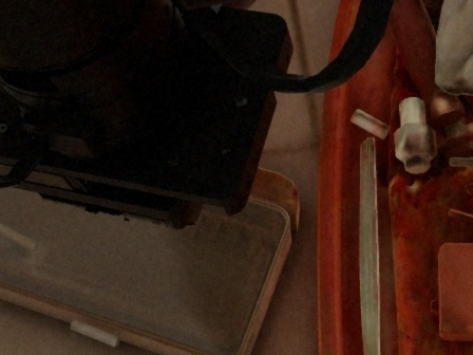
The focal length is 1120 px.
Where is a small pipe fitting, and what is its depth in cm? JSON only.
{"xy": [410, 145], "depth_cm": 50.6}
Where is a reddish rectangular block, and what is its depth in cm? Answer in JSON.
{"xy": [454, 265], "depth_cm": 47.9}
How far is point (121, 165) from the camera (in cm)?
34.3
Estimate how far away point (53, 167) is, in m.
0.348
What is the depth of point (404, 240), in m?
0.513
